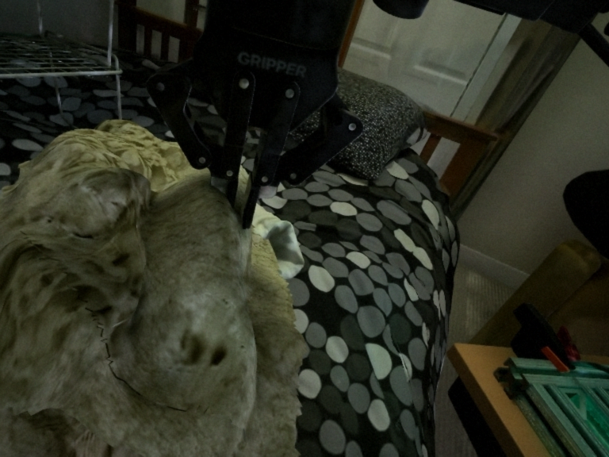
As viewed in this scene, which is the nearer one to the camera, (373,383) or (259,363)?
(259,363)

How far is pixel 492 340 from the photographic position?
4.813ft

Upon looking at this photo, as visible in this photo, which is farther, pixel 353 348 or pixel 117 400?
pixel 353 348

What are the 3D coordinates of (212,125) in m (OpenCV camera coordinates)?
(-0.246, -0.273, 0.888)

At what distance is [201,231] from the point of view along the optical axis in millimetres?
176

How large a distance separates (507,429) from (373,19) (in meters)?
1.900

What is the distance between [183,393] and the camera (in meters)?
0.147

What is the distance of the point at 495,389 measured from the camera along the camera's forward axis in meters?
0.472

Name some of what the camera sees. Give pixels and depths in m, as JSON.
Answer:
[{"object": "wire shelf rack", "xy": [54, 43], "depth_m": 0.627}]

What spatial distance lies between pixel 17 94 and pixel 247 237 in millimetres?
910

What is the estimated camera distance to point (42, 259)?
5.83 inches

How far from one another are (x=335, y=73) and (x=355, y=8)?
3.699 ft

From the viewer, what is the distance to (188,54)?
151.3cm

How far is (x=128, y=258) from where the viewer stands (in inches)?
6.50

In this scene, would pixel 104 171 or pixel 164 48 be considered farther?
pixel 164 48

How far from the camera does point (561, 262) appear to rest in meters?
1.259

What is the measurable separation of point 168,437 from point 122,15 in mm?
1834

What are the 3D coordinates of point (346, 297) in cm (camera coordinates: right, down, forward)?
(5.5, 9.5, 48.3)
